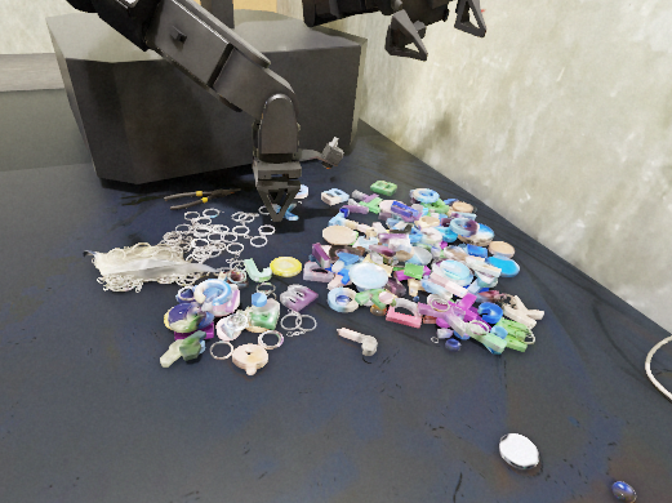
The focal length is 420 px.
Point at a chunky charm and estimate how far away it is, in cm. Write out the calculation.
Pixel: (267, 319)
Edge pixels: (246, 309), (278, 315)
Size in the image = sqrt((278 - 246)**2 + (315 - 309)**2) = 33 px
Physical size ~ 4.3 cm
Depth = focal length * physical size / size in the image = 420 * 4.3 / 33 = 54.7 cm
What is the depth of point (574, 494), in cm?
38.5
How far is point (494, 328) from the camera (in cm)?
53.3
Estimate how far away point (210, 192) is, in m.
0.812
